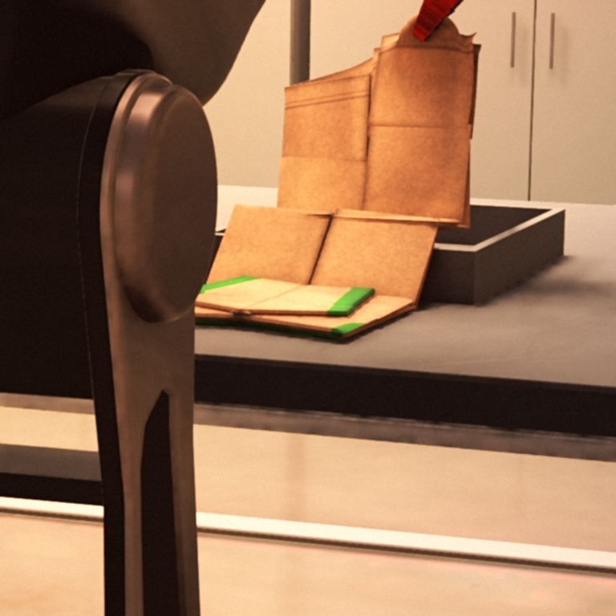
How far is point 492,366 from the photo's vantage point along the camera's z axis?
123.3 cm

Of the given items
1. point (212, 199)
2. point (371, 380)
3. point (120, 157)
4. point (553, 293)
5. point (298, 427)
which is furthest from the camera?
point (553, 293)

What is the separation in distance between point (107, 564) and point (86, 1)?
24.7 centimetres

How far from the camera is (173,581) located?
957 millimetres

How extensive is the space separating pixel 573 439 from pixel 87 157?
1.757 ft

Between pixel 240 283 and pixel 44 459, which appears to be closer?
pixel 44 459

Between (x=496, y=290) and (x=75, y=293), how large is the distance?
678 millimetres

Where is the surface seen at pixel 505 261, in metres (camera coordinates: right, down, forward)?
(0.148, -0.035, 1.523)

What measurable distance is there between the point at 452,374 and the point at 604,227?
2.359 feet

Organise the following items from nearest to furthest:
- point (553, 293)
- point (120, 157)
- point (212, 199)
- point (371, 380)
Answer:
point (120, 157) → point (212, 199) → point (371, 380) → point (553, 293)

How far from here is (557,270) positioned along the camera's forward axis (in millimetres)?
1620

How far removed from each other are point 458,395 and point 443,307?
237mm

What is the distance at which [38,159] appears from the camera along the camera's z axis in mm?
857

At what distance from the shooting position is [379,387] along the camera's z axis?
1223 millimetres

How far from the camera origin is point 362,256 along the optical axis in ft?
4.754

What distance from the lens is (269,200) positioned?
6.759ft

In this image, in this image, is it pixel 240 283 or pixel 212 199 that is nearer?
pixel 212 199

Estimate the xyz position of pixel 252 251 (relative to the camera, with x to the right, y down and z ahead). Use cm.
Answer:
(-4.0, -4.1, 147.9)

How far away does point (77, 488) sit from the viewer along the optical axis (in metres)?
0.923

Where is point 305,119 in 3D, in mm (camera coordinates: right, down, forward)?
(-2, -148, 1596)

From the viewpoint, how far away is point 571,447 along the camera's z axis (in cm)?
129.5

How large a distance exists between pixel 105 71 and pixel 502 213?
86.0 cm

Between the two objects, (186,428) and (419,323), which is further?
(419,323)
